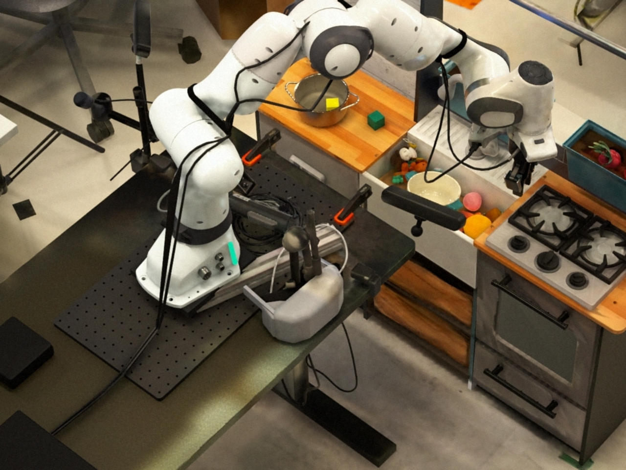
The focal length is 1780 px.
> distance from camera to the spot at column 470, row 439?
A: 6.67 metres B: 4.26 metres
B
> Find the depth of the radish near column 613, row 159.
A: 2.50 metres B: 3.85 metres
B
> Depth reading at the stove knob near column 551, row 264?
A: 2.07 metres B: 13.14 metres C: 3.83 metres D: 7.10 metres
C
> Could you estimate how far the spot at column 98, row 321 is from the camera?
A: 1.78 metres B: 3.62 metres
B
> How far is the grey faceted shell near column 284, row 311 from me, looking through this camera?
A: 3.52 metres B: 2.20 metres
A
> What's the distance to the spot at column 184, row 97 from the camera position?
A: 5.96 metres B: 3.38 metres C: 1.08 metres D: 1.91 metres
B
> Where along the depth axis is the spot at column 124, row 220, counting from the camera?
A: 29.00 metres B: 3.80 metres C: 7.49 metres D: 14.73 metres
B
> Quick one: depth of the spot at column 427, row 391?
A: 4.36 metres B: 9.51 metres
A
